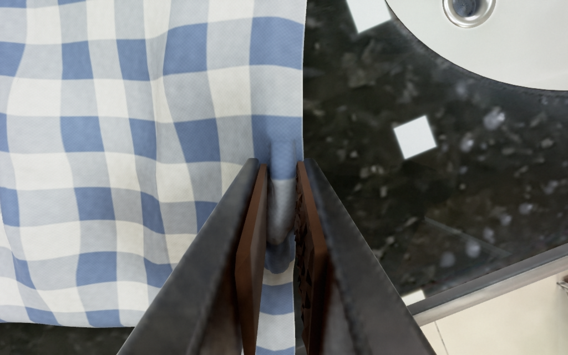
Which is closest to the camera between pixel (290, 39) and pixel (561, 40)? -> pixel (290, 39)
need distance pixel (475, 121) to pixel (132, 284) -> 221 mm
Would you say pixel (132, 284) sits under 100 mm away from the camera? Reply YES or NO. -> NO
Pixel (67, 117) and pixel (105, 349): distance? -> 145 mm
For this image, determine the depth of pixel (475, 121). -> 143 mm
Which of pixel (105, 349) and pixel (67, 117) is at the front, depth-wise? -> pixel (67, 117)
